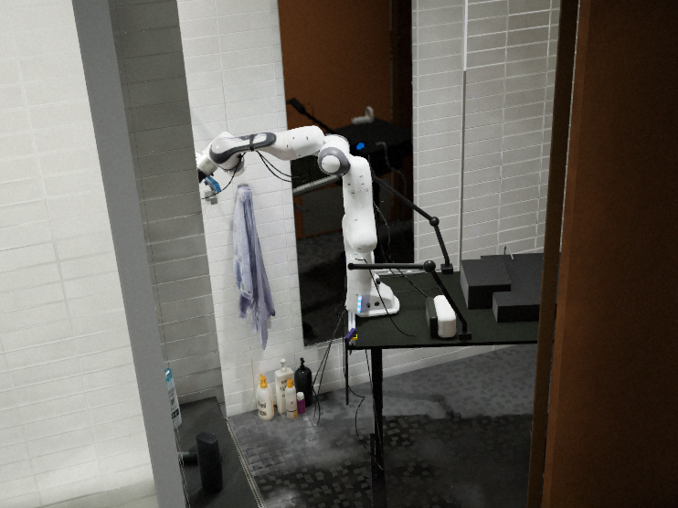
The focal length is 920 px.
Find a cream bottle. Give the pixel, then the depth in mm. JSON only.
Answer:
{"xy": [281, 380], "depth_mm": 4545}

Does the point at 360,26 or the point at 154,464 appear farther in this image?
the point at 360,26

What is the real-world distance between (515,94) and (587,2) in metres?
2.130

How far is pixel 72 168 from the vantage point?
2903 mm

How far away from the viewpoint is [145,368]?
6.894ft

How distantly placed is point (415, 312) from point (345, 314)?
279mm

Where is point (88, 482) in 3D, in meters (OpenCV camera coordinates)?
(-0.930, 0.849, 3.409)

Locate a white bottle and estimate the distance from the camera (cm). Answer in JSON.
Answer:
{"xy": [263, 398], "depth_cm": 454.3}

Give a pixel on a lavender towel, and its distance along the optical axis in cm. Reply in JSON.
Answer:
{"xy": [243, 234], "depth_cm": 410.1}

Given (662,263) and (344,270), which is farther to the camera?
(344,270)

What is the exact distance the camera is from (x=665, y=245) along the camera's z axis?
9.029 feet

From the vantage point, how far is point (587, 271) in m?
2.689

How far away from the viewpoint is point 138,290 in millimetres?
2013

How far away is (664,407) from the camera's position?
306.0 cm

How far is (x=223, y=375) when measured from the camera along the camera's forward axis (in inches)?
178.50

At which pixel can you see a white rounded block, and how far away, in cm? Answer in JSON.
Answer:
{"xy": [445, 323], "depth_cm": 345.9}

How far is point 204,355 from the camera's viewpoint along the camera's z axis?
3170mm

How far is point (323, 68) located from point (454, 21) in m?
0.654

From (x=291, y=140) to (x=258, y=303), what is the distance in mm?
1112

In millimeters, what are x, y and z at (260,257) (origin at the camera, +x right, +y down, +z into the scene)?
(-365, 15, 4299)
